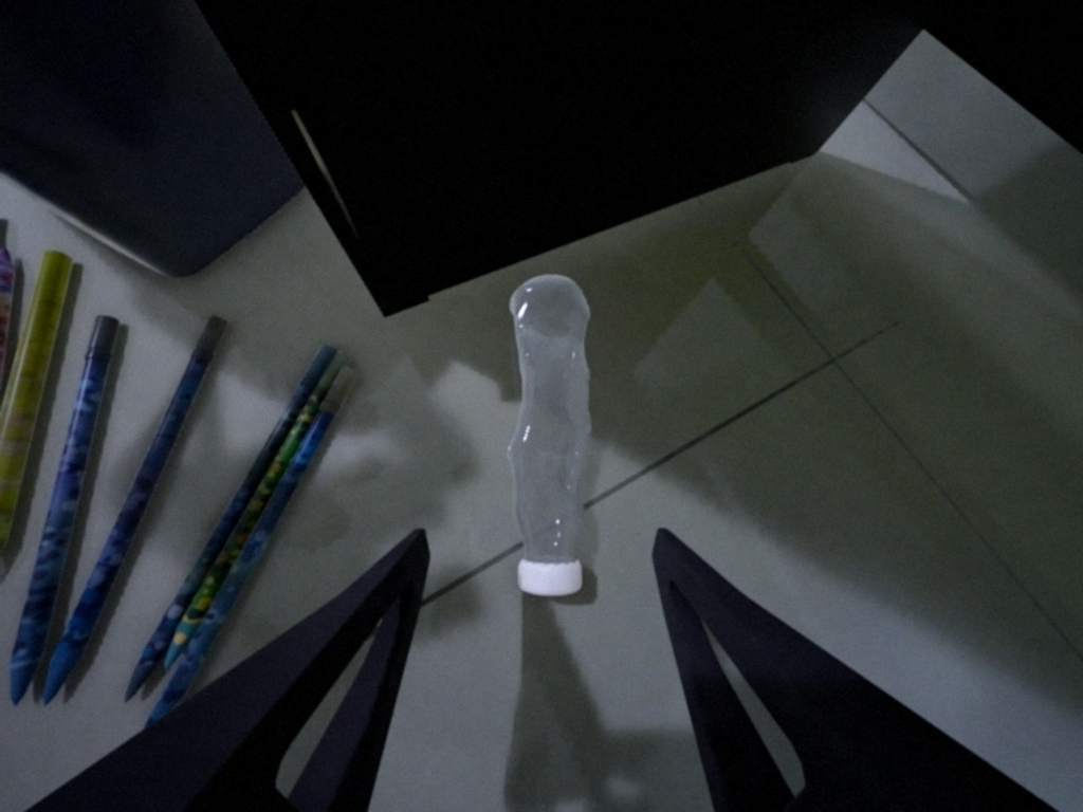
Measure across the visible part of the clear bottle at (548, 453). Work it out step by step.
True size ≈ 14.3 cm
Edges: (548, 274), (548, 563)
Size in pixels = 563 − 274 = 289 px
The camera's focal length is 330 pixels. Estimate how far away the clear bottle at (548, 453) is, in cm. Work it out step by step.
Depth = focal length × true size / size in pixels = 330 × 14.3 / 289 = 16.3 cm
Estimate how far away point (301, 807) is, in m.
0.07
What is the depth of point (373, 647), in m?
0.09
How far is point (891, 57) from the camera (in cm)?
23.3
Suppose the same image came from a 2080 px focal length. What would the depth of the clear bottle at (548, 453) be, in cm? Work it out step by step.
Depth = focal length × true size / size in pixels = 2080 × 14.3 / 289 = 102.9 cm
